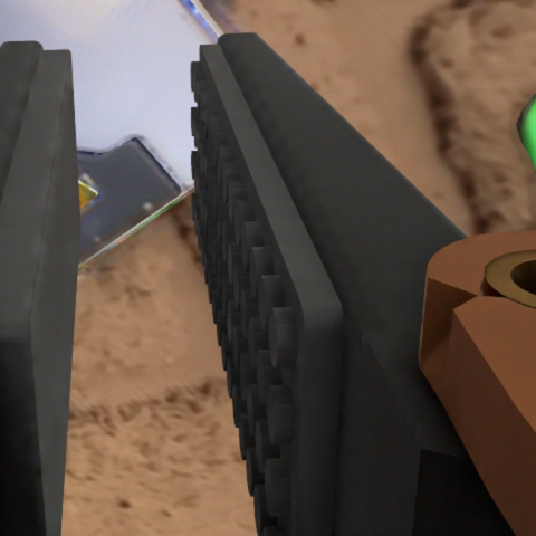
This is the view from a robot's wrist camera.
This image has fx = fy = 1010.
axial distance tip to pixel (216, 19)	86 mm.
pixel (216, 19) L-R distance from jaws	17 mm right.
